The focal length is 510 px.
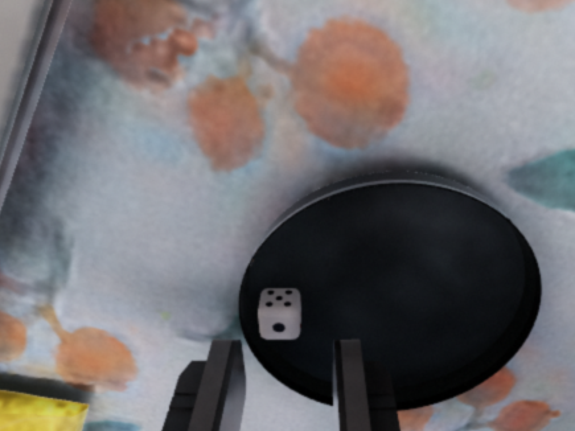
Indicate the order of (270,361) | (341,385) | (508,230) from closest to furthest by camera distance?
(341,385)
(508,230)
(270,361)

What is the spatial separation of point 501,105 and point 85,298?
0.13m

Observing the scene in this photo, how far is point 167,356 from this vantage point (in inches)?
6.77

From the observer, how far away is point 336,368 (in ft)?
0.39

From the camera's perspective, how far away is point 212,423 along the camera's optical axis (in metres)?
0.11

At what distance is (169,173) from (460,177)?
0.08m

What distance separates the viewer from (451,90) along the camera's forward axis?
4.72 inches

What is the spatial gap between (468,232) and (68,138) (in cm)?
10.6

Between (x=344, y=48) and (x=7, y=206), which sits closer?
(x=344, y=48)

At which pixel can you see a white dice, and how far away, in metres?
(279,313), 0.139 metres

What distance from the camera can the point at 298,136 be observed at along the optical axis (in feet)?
0.42

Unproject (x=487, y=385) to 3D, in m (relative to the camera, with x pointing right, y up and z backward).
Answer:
(0.070, -0.060, -0.171)

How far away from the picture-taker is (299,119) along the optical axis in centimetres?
12.6

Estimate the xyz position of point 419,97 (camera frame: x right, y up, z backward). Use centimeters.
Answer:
(3.1, 2.8, -12.1)

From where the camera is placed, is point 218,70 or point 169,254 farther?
point 169,254

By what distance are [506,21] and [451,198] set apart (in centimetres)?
4.2

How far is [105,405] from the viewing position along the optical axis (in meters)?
0.19

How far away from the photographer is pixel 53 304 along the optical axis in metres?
0.16
